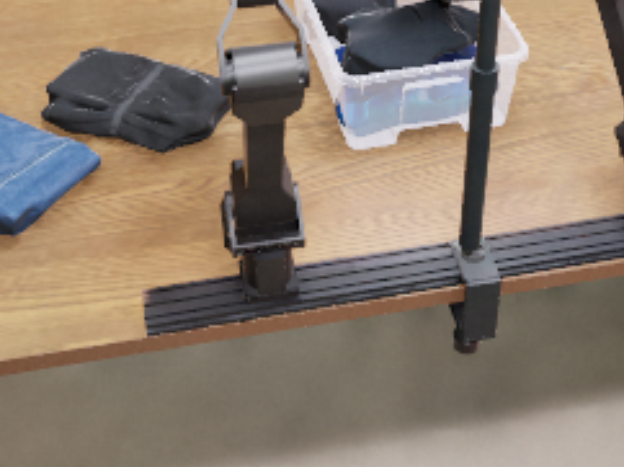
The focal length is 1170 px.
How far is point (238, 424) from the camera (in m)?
2.183
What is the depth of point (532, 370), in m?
2.321
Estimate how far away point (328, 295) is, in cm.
139.2
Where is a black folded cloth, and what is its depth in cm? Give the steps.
Pixel: (117, 96)
Endpoints: (52, 81), (221, 120)
Size in the image = √((221 - 52)² + (120 - 81)²) = 173 px
Real size ≈ 24.1 cm
Distance = focal length × real size / size in the image = 1170 × 24.1 / 173 = 163.0 cm
